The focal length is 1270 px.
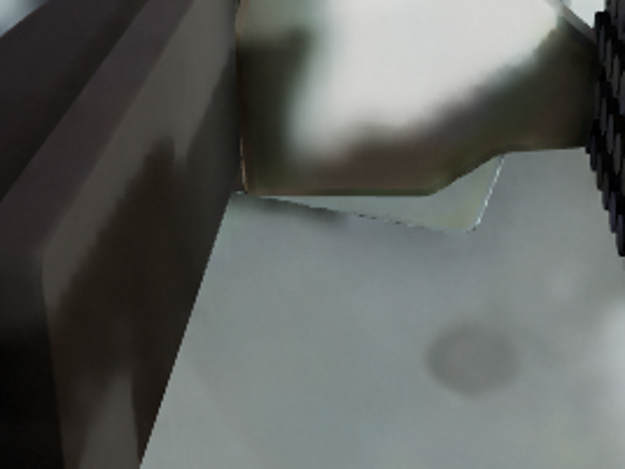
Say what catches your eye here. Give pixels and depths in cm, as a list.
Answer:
- small white shard (397, 54): 10.7 cm

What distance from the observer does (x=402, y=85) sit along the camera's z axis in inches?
4.24

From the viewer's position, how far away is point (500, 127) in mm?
109

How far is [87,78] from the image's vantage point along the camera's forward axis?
71 millimetres

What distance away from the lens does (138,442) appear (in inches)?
2.81

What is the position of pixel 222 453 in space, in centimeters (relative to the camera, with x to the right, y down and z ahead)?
(-1.1, 2.8, 16.4)

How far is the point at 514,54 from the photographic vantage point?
106 millimetres

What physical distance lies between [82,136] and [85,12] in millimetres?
20

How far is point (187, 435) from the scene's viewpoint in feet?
0.535

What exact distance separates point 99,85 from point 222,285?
0.087 m

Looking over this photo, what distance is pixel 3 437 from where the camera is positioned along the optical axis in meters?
0.055

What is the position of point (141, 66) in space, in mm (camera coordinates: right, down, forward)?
(-10, -10, 73)

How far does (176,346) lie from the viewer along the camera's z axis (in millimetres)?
82

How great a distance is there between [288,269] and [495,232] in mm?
26
